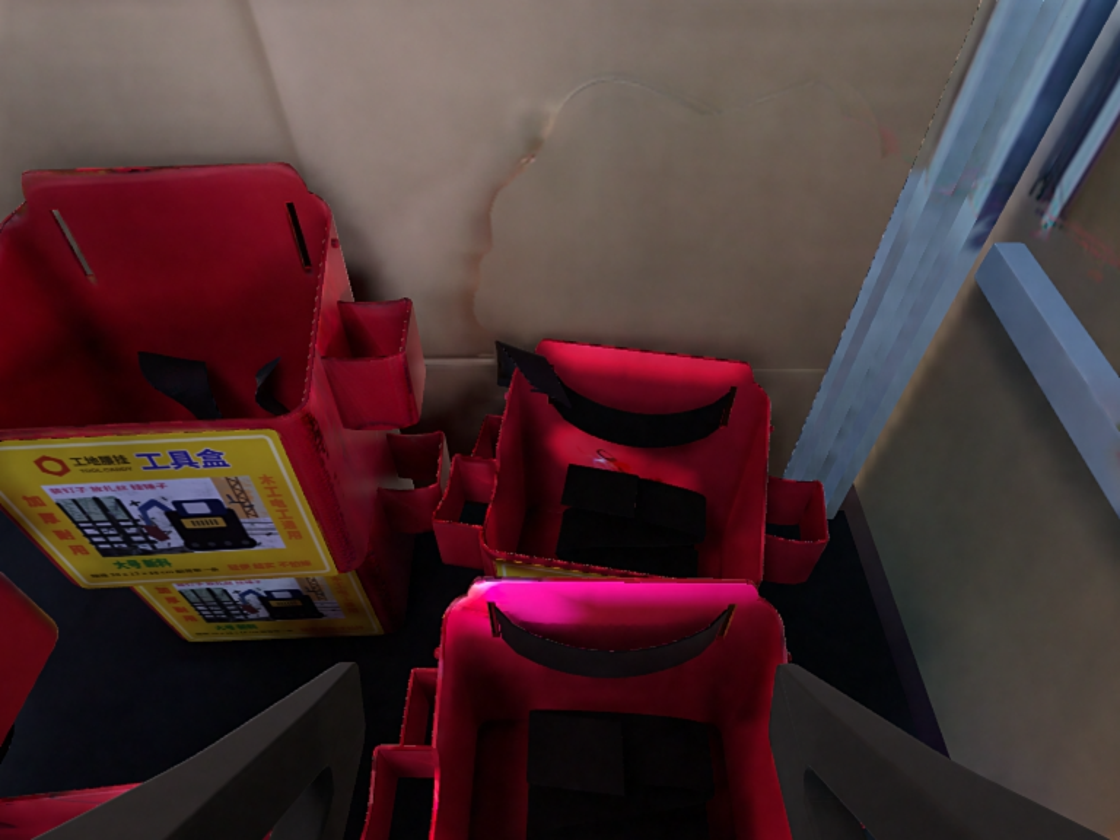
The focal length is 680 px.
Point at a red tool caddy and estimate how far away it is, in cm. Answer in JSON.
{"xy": [220, 498], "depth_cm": 29.7}
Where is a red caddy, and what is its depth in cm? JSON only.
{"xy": [649, 463], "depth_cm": 45.3}
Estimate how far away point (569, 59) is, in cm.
28.3
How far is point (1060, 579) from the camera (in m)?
0.311
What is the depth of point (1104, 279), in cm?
28.6
